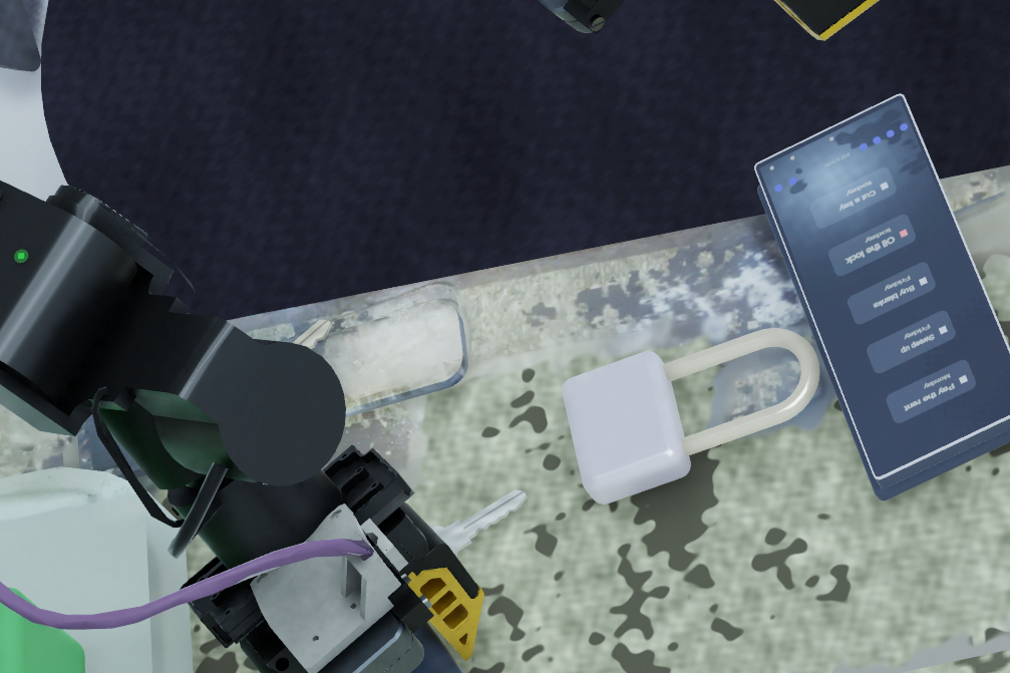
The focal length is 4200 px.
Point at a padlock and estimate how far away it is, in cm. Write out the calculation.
Location: (637, 449)
Edges: (573, 446), (818, 360)
Apparent span = √((818 - 573)² + (446 - 360)²) = 260 px
Physical span ≈ 11.2 cm
Distance = focal length × physical span / apparent span = 4200 × 11.2 / 260 = 180.9 cm
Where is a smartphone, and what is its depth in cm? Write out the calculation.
Location: (905, 243)
Edges: (811, 331), (974, 262)
Apparent span = √((974 - 811)² + (331 - 262)²) = 177 px
Physical span ≈ 7.5 cm
Distance = focal length × physical span / apparent span = 4200 × 7.5 / 177 = 178.0 cm
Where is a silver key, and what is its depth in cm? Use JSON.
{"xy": [492, 514], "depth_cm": 183.1}
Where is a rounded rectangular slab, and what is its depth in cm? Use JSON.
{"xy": [409, 363], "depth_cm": 187.5}
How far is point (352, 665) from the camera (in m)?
1.684
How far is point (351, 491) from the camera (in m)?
1.765
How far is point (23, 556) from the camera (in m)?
1.870
